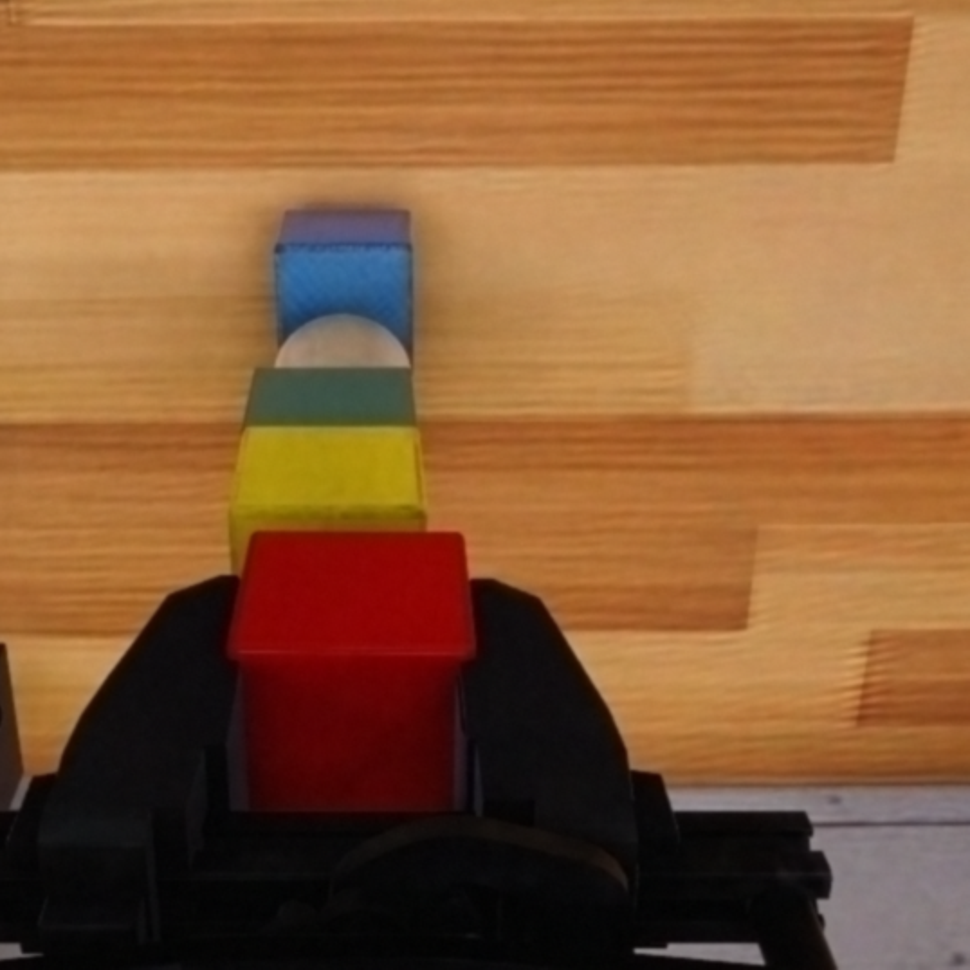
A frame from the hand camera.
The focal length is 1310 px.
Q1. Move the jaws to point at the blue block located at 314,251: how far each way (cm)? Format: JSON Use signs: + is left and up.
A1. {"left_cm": 1.1, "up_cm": 2.8}

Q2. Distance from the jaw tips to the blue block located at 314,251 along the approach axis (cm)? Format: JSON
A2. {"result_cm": 10.3}

